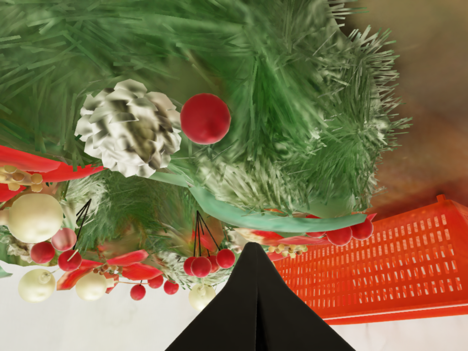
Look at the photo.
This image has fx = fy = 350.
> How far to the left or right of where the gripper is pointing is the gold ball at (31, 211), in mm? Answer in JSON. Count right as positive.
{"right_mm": -97}
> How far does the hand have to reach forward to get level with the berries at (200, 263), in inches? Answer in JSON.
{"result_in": 3.2}
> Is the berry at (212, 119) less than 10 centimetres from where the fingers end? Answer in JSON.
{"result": true}
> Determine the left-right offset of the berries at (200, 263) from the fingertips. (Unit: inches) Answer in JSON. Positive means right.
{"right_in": -1.2}
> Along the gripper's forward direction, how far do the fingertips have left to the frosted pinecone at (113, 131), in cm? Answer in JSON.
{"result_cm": 2.1}
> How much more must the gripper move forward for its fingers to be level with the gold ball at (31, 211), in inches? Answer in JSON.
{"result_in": 1.3}
